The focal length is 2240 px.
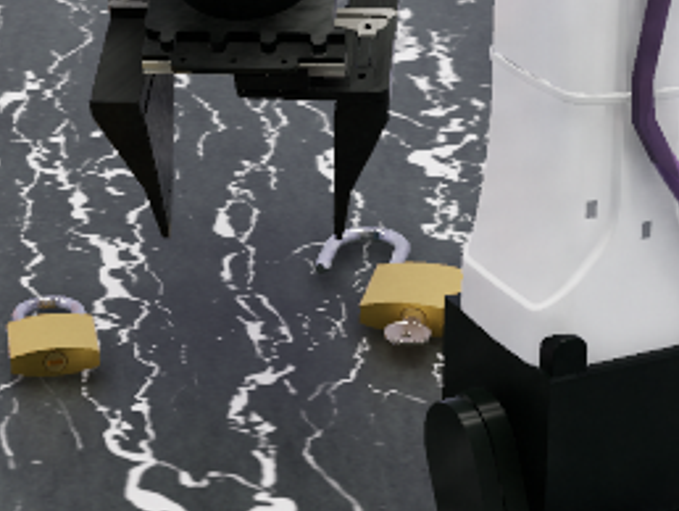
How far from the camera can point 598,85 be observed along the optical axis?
1.963 feet

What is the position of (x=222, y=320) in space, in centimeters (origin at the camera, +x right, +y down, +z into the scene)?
(-5.1, 2.8, 97.6)

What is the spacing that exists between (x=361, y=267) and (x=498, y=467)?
1.281ft

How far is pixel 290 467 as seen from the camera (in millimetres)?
874

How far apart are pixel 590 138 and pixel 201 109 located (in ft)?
1.94

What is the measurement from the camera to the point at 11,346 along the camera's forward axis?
36.45 inches

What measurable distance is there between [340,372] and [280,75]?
13.9 cm

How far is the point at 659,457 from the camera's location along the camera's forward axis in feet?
2.12

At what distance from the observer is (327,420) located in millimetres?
906

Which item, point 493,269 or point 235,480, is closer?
point 493,269

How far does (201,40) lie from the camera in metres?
0.88

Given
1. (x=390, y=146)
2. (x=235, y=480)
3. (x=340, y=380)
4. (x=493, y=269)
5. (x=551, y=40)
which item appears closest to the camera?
(x=551, y=40)

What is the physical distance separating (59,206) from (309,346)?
175 mm

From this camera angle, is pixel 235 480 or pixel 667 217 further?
pixel 235 480

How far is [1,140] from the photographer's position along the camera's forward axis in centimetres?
113.3

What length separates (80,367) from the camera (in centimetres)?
92.5

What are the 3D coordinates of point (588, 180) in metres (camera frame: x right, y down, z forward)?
(0.067, -0.020, 0.609)
